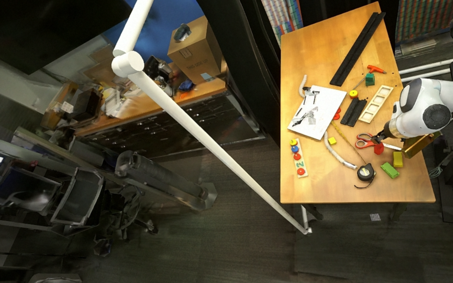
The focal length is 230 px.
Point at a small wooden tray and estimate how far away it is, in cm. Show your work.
Pixel: (371, 107)
Edge pixels: (363, 122), (388, 86)
Apparent span = √((388 − 363)² + (122 − 86)²) = 44 px
Actual span ≈ 21.7 cm
Distance = focal length × actual span / apparent span = 230 × 21.7 / 44 = 113.4 cm
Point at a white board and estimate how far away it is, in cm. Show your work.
Pixel: (308, 114)
Edge pixels: (300, 104), (333, 116)
Apparent span = √((333 − 300)² + (116 − 104)²) = 35 px
Actual span ≈ 19.6 cm
Distance = focal length × actual span / apparent span = 230 × 19.6 / 35 = 128.8 cm
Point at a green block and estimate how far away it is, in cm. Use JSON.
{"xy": [388, 168], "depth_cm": 97.3}
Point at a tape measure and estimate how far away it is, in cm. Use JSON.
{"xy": [365, 176], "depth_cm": 99.4}
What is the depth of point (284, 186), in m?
1.18
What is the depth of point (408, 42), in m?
2.04
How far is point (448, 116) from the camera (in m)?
0.65
